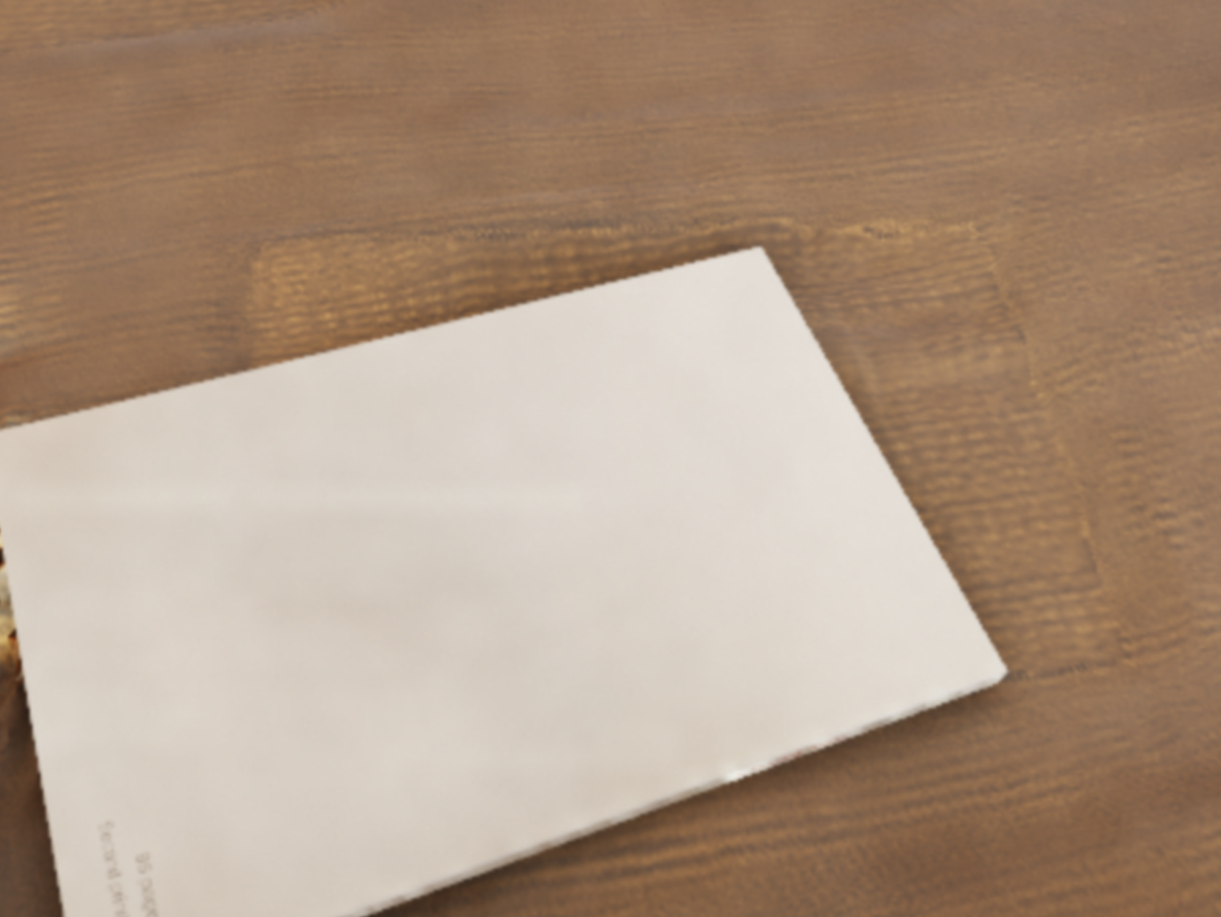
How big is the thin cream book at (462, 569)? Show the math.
Actual span ~ 18.6 cm
Edges: (33, 728), (862, 422)
Apparent span = sqrt((862 - 33)**2 + (728 - 422)**2) = 884 px
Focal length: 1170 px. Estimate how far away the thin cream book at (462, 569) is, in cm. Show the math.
Depth = focal length * actual span / apparent span = 1170 * 18.6 / 884 = 24.6 cm
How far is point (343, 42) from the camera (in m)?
0.331
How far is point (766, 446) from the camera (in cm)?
26.9
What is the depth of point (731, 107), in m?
0.334
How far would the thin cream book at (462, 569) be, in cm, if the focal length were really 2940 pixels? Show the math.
Depth = focal length * actual span / apparent span = 2940 * 18.6 / 884 = 61.9 cm
